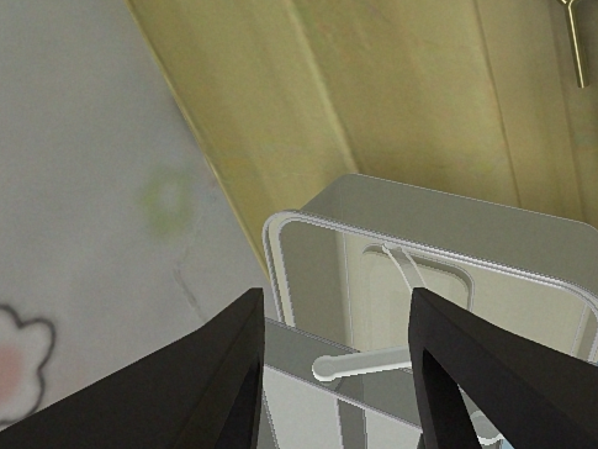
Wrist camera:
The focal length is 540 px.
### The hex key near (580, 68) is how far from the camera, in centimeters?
Seen from the camera, the hex key near (580, 68) lies at a depth of 21 cm.

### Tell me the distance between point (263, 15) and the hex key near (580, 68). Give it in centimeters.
A string stretched from point (263, 15) to the hex key near (580, 68) would measure 15 cm.

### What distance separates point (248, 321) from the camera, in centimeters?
Along the camera's viewing axis, point (248, 321) is 9 cm out.

